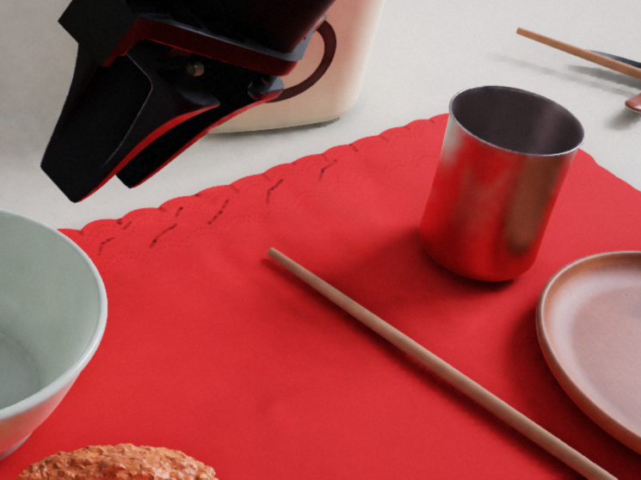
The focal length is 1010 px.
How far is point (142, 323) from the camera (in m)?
0.465
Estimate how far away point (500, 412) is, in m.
0.436
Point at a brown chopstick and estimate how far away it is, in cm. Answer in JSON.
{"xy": [387, 332], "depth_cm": 46.9}
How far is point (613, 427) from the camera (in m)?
0.424
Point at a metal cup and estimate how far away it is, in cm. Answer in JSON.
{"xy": [520, 160], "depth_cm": 46.8}
